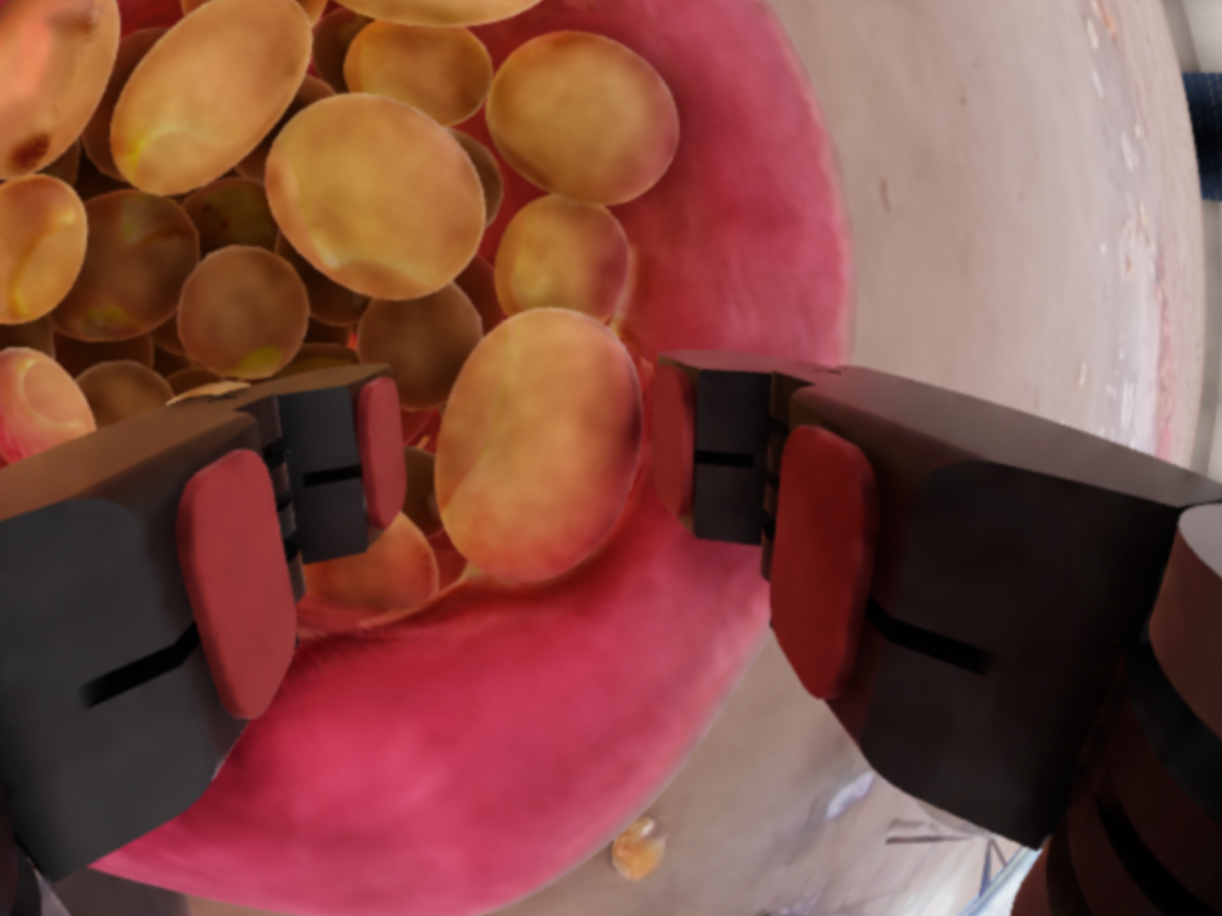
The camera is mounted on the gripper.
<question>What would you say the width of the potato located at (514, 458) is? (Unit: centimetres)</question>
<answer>About 5.8 centimeters, judging by the image.</answer>
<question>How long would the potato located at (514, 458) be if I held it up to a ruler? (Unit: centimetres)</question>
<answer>Around 8.1 centimeters, longest side.</answer>
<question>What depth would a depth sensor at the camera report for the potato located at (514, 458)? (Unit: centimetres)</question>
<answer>Depth: 16.6 centimeters.</answer>
